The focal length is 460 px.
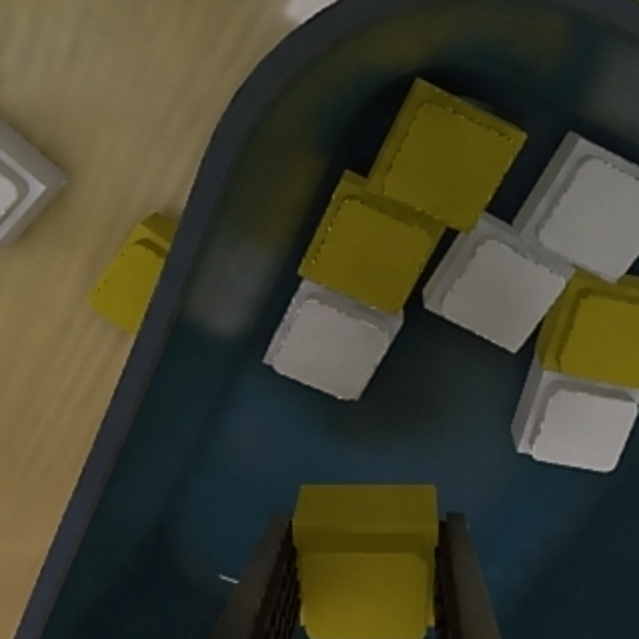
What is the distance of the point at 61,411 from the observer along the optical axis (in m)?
0.197

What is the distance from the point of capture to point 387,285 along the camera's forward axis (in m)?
0.127

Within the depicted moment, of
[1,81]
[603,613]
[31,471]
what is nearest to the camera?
[1,81]

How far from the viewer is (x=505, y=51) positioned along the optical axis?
3.08 inches

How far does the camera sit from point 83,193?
14.8cm

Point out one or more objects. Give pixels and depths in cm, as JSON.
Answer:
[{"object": "yellow square brick", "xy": [373, 575], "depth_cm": 11.8}, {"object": "white brick", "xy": [317, 321], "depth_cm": 13.7}]

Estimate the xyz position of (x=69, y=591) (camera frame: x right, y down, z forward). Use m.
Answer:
(-0.054, 0.055, 0.151)

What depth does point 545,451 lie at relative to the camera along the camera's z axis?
0.150 meters

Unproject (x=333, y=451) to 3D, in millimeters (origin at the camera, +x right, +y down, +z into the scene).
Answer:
(10, 36, 183)

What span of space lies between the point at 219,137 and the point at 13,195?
9.1 cm

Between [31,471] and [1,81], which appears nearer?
[1,81]

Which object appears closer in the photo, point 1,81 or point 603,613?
point 1,81

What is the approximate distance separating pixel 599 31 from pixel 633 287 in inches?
3.41

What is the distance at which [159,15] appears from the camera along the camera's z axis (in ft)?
0.372

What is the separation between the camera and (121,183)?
0.144m

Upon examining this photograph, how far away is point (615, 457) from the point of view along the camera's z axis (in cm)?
14.6

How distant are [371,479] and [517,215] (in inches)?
4.28

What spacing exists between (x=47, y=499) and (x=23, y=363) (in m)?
0.059
